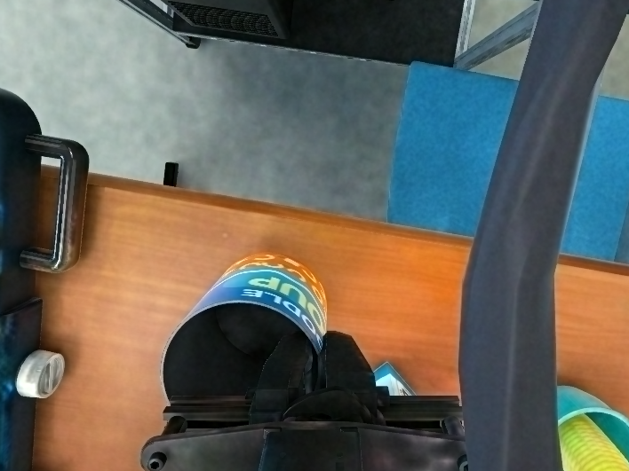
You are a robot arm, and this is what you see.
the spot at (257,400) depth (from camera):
15 centimetres.
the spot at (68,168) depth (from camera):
27 centimetres.
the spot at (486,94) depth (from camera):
46 centimetres.
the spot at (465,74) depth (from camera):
46 centimetres.
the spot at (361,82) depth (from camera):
92 centimetres.
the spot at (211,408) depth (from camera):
16 centimetres.
